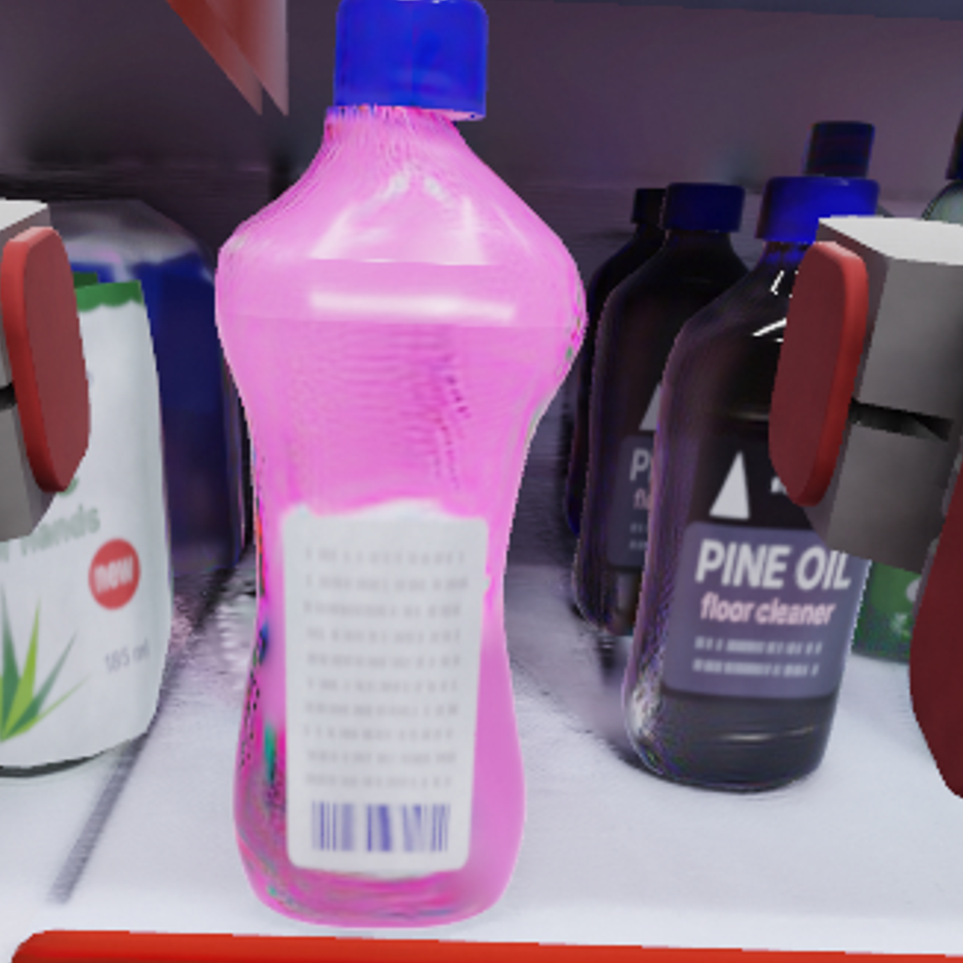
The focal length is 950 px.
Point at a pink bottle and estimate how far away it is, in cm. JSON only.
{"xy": [393, 375], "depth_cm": 19.3}
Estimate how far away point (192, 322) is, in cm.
45.5
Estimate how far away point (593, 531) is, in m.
0.420
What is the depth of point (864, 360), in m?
0.107
